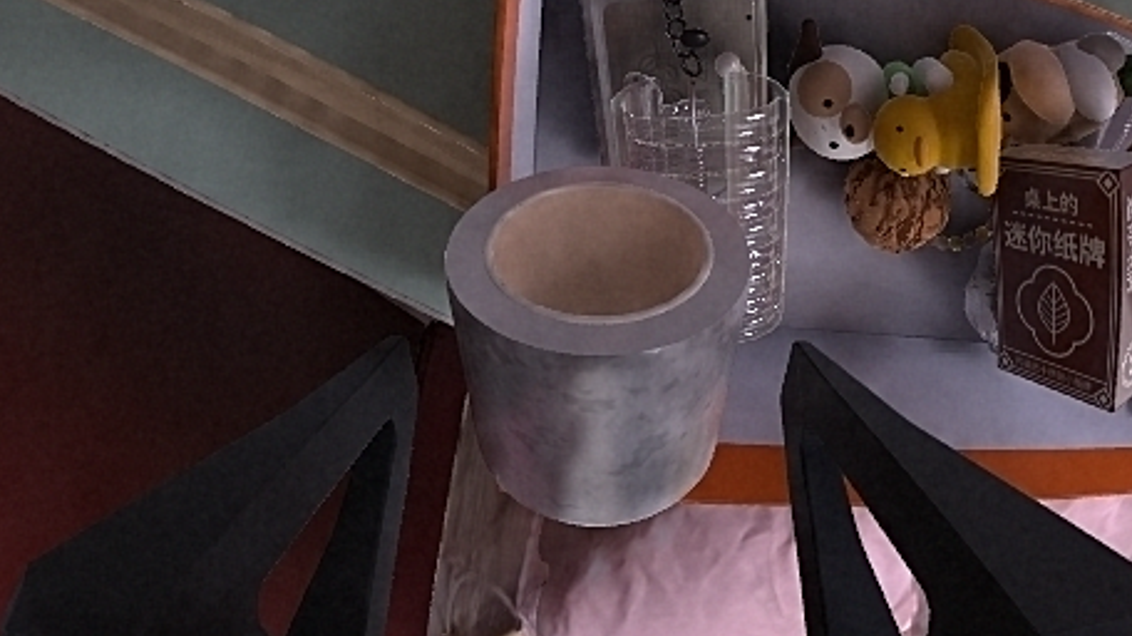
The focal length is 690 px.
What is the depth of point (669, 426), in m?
0.10
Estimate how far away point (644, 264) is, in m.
0.12
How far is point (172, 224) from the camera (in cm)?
68.8
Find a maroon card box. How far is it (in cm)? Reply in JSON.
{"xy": [1066, 204], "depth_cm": 13.6}
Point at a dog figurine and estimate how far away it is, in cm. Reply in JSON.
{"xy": [865, 98], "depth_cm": 14.5}
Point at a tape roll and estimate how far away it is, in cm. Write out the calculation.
Pixel: (562, 294)
Opposite edges: (598, 166), (598, 526)
Size in the image = 526 - 166 = 360 px
Physical size ≈ 6.0 cm
Depth = focal length × physical size / size in the image = 690 × 6.0 / 360 = 11.5 cm
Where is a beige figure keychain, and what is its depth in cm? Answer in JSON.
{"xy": [1056, 100], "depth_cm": 13.0}
